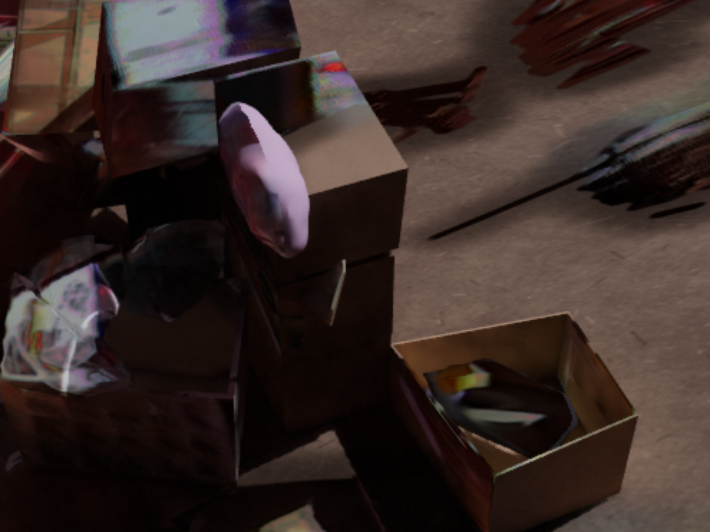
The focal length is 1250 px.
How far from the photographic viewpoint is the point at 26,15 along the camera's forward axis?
302.8 cm

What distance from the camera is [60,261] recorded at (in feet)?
9.48

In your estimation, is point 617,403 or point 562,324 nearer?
point 617,403

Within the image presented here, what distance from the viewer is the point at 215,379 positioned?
3.05m

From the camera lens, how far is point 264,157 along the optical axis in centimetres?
234.2

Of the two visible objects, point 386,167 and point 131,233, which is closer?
point 386,167

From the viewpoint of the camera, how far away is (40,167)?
2930mm

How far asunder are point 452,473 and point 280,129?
0.85 metres

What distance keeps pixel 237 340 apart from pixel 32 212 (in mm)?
619

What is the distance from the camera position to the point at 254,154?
2347 mm

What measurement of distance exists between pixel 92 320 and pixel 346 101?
0.70m

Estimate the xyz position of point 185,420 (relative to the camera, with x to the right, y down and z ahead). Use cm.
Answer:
(-35.1, 32.4, 267.6)

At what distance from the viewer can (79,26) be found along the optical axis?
301.2 centimetres

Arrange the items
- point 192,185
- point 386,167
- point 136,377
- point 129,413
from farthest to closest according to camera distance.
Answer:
point 136,377 > point 192,185 > point 129,413 > point 386,167

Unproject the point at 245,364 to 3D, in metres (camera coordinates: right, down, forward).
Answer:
(-0.248, 0.228, 2.933)

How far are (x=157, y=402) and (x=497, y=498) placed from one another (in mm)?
731

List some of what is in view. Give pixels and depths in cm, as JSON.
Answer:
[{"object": "dark bag", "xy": [168, 266], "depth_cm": 283.4}, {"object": "red printed box", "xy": [20, 190], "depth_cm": 291.4}, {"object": "brown box", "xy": [346, 172], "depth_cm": 248.1}]

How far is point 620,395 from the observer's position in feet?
8.85
